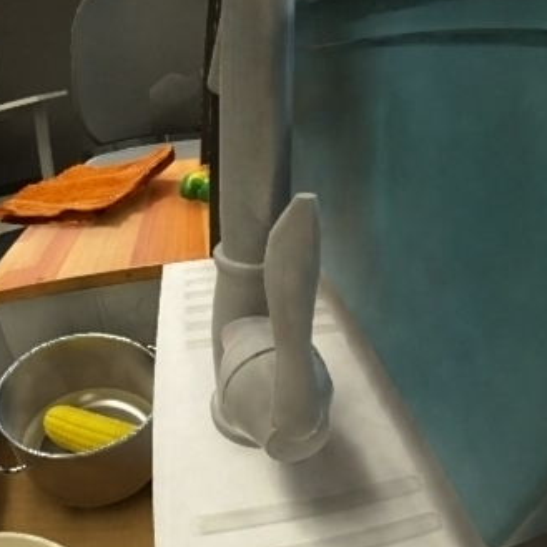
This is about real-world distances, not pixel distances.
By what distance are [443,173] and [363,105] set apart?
0.05 meters

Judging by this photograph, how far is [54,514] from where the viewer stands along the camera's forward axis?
22.1cm

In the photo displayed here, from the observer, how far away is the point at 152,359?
0.954 ft

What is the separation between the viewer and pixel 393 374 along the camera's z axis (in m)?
0.12

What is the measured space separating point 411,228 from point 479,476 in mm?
60

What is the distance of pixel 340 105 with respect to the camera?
14.2 centimetres

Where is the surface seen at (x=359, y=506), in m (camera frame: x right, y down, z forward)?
(0.030, 0.083, 0.135)

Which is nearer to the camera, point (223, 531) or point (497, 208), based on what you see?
point (497, 208)

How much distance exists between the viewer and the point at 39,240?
0.39 meters

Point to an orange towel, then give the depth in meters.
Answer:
(98,193), 0.445 meters

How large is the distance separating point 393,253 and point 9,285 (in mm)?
310

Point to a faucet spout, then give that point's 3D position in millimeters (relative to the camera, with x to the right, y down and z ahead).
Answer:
(248, 102), at (-8, -49, 116)

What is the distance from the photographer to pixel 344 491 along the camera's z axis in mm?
142

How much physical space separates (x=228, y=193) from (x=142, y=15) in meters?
1.24

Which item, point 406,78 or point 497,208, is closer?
point 497,208

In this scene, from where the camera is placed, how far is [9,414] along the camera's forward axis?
247 millimetres

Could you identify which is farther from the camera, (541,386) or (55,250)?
(55,250)

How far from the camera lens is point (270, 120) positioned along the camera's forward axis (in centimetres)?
11.9

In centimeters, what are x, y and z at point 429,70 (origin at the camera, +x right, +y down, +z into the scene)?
(3.2, -4.6, 8.3)
